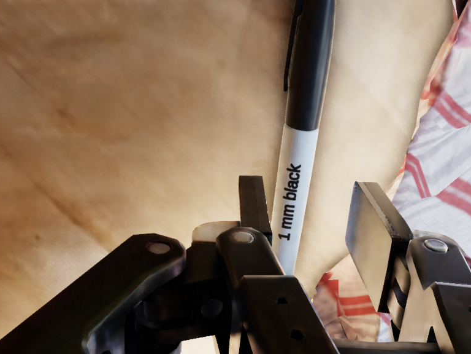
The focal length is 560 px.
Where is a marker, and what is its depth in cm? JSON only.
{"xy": [285, 233], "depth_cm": 20.5}
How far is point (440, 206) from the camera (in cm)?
19.5
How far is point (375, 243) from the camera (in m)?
0.146
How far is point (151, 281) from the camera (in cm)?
10.9
